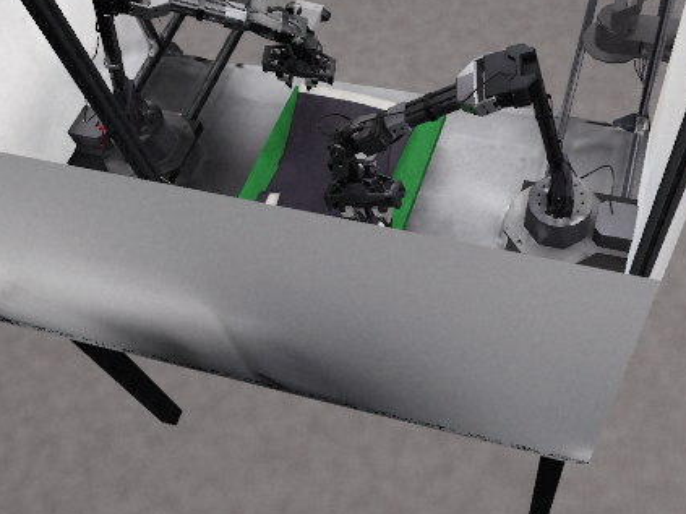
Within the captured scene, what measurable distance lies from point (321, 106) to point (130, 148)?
867mm

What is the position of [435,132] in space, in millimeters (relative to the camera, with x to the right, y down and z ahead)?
(201, -270, 1623)

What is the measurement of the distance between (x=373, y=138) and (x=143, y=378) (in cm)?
109.8

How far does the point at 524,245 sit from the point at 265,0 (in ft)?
2.244

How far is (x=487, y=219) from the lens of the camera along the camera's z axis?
1566mm

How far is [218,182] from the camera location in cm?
174.0

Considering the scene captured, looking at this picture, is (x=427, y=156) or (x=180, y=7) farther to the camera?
(x=427, y=156)

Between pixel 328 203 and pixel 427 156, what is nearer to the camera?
pixel 328 203

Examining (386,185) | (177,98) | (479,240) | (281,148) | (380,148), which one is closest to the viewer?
(380,148)

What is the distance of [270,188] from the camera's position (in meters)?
1.607

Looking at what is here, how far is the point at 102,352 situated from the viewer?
184.4cm

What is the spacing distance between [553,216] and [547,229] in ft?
0.097

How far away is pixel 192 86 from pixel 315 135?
426mm

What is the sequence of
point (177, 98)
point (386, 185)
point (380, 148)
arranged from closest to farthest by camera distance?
1. point (380, 148)
2. point (386, 185)
3. point (177, 98)

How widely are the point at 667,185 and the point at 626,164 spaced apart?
3.291 ft

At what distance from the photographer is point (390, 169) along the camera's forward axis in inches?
62.11

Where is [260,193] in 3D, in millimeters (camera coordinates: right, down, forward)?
(-170, -131, 1599)

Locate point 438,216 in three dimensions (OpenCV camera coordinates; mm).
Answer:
(204, -87, 1591)

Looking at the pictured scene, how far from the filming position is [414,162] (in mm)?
1588

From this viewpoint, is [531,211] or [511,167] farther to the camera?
[511,167]

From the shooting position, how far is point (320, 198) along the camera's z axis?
5.156 ft

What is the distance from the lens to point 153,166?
3.084 feet

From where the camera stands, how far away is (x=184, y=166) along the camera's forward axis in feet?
5.847
